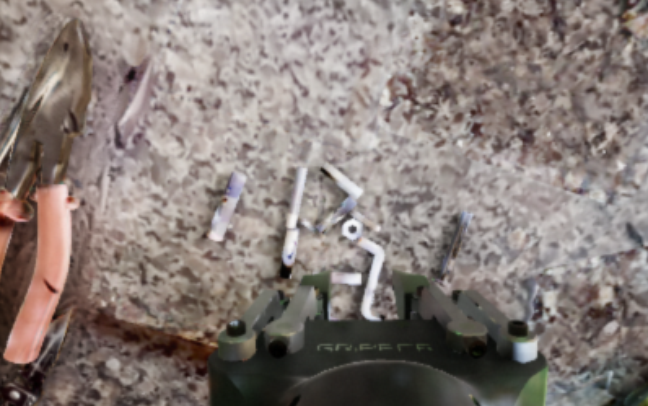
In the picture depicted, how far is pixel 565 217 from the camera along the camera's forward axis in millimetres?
267

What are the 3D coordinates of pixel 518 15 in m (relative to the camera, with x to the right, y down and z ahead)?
(0.117, -0.113, 0.253)

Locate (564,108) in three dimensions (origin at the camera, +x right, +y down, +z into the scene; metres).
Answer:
(0.149, -0.058, 0.259)

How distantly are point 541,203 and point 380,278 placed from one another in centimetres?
11.4

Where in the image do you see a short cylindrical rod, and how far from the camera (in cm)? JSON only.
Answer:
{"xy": [222, 209], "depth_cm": 26.8}

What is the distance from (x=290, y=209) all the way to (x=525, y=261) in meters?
0.155

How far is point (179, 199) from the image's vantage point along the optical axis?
0.915 feet

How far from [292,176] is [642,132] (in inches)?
8.67

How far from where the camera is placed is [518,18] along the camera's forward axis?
0.832ft

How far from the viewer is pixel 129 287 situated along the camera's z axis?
0.946ft

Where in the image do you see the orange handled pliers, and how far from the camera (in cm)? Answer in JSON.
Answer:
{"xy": [56, 127], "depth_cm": 26.1}

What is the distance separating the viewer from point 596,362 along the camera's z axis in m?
0.278

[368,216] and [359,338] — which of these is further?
[368,216]

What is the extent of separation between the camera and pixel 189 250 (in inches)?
11.14

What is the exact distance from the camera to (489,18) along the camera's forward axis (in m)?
0.255

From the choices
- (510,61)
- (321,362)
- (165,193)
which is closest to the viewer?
(321,362)

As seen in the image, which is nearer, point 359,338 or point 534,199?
point 359,338

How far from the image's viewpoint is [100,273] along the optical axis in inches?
11.35

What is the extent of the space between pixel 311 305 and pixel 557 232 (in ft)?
0.638
